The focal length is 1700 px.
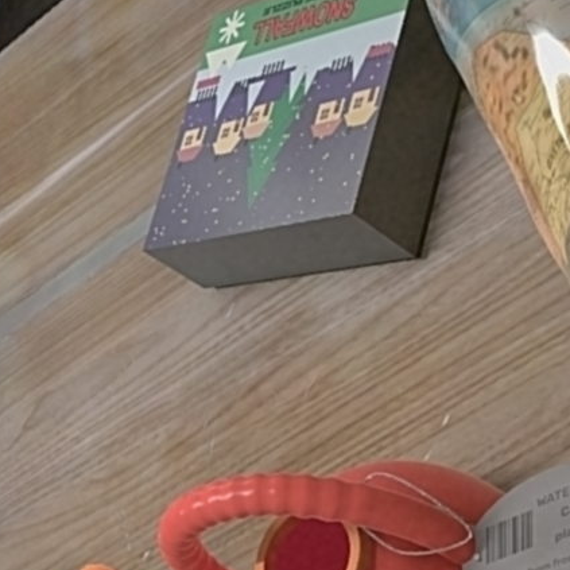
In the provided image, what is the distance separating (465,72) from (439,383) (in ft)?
0.468

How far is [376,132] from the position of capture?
0.818 meters

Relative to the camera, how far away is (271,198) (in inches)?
33.44

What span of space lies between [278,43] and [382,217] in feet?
0.467

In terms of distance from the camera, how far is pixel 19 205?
3.738ft

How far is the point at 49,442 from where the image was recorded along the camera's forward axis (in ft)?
3.244

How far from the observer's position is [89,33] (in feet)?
3.865

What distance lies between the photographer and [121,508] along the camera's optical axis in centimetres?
91.2

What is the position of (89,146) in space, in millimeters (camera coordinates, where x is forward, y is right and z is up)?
(1109, -127, 90)

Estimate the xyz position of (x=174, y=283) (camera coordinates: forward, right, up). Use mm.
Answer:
(972, -63, 1)

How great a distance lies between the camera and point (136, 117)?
1.083 meters

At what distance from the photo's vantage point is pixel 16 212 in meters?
1.138
